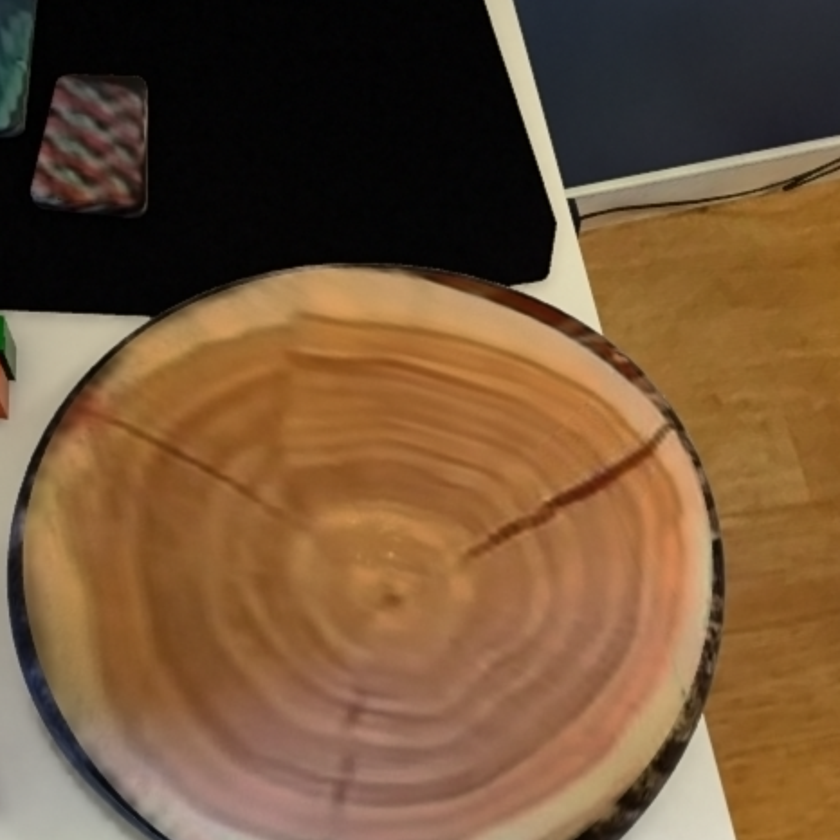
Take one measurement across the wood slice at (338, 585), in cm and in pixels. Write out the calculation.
Actual size ~ 35.8 cm
Edge pixels: (7, 585), (725, 585)
Size in pixels = 725 - 7 = 718 px
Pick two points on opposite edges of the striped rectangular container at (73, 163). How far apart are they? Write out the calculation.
Actual size ~ 6.4 cm
Edge pixels: (41, 144), (147, 147)
Size in pixels = sqrt((147 - 41)**2 + (147 - 144)**2) = 106 px
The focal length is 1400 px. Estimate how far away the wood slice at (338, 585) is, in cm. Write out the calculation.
Depth = focal length * actual size / size in pixels = 1400 * 35.8 / 718 = 69.8 cm
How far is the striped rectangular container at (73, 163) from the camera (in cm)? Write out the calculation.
Depth = focal length * actual size / size in pixels = 1400 * 6.4 / 106 = 84.5 cm
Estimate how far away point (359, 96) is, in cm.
94.9
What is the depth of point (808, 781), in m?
1.512
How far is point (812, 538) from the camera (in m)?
1.659
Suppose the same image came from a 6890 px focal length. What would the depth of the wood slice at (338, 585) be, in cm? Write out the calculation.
Depth = focal length * actual size / size in pixels = 6890 * 35.8 / 718 = 343.5 cm
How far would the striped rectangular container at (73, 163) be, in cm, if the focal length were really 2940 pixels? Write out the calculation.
Depth = focal length * actual size / size in pixels = 2940 * 6.4 / 106 = 177.5 cm
